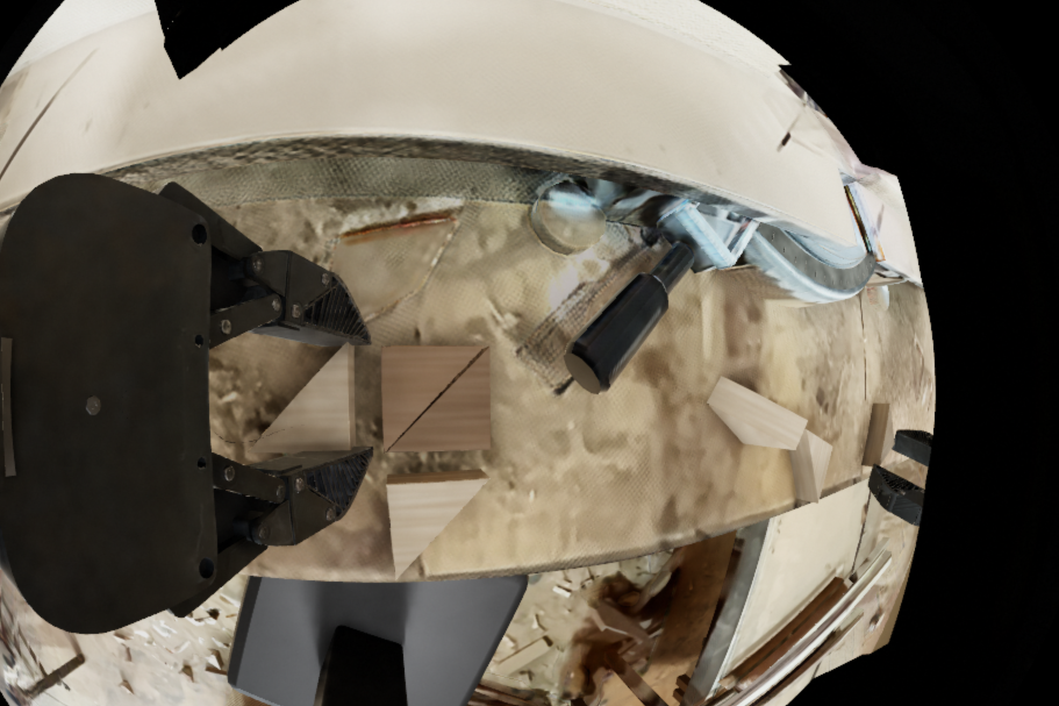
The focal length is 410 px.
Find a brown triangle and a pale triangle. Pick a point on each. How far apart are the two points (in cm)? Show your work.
Brown triangle: at (410, 379), depth ≈ 18.8 cm
Pale triangle: at (330, 418), depth ≈ 17.1 cm
Offset in the image plane ≈ 3.7 cm
Depth offset = 18.8 - 17.1 = 1.7 cm
Straight-line distance = √(offset in the image plane² + depth offset²) = √(3.7² + 1.7²) = 4.1 cm
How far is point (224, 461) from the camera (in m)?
0.09
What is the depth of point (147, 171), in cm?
11.4
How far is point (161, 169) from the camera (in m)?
0.12
